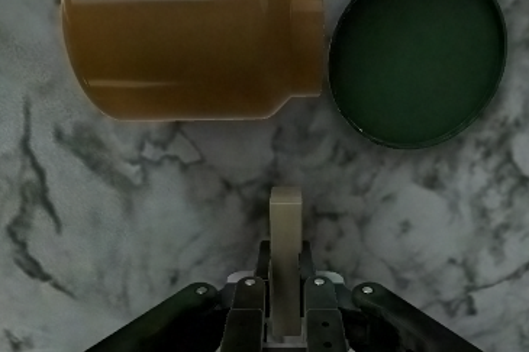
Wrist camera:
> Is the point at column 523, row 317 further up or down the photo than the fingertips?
In the photo, the point at column 523, row 317 appears further down.
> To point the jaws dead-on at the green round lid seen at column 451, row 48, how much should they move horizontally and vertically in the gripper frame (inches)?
Jog 3.2 inches right and 4.1 inches up.
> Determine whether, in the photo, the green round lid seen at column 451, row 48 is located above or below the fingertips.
In the photo, the green round lid seen at column 451, row 48 is above the fingertips.
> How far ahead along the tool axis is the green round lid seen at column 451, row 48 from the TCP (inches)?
It's 0.9 inches.
